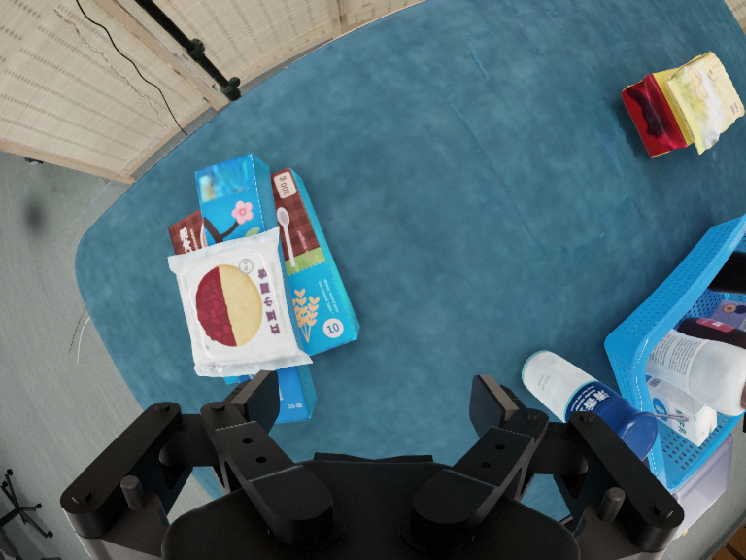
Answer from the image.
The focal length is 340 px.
| fingertip plane to the white snack pack at pixel column 224, row 292 | 6.5 cm |
| Euclidean distance to the blue-capped bottle at pixel column 554, row 381 from fingertips | 21.5 cm |
| lateral correction for the white snack pack at pixel column 224, row 292 | Left |
| gripper aim correction toward the yellow snack bag at pixel column 699, row 84 | Right by 35.7 cm / up by 25.7 cm |
| depth of the yellow snack bag at pixel column 699, row 84 | 20.3 cm |
